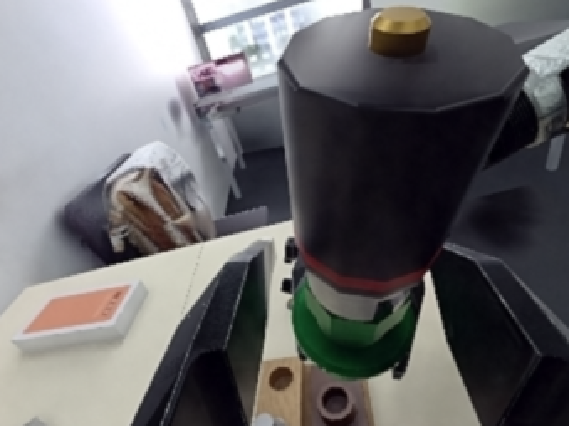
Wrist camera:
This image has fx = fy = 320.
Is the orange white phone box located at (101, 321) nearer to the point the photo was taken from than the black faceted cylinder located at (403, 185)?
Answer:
No
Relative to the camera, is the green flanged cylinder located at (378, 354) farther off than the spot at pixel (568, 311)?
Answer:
No
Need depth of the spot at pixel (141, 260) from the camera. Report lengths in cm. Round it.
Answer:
Approx. 67 centimeters
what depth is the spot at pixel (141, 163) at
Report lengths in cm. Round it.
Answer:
Approx. 98 centimeters
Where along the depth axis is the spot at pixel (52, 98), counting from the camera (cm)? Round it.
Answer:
Approx. 99 centimeters
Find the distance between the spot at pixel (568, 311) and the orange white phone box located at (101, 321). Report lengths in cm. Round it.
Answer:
Approx. 142 centimeters
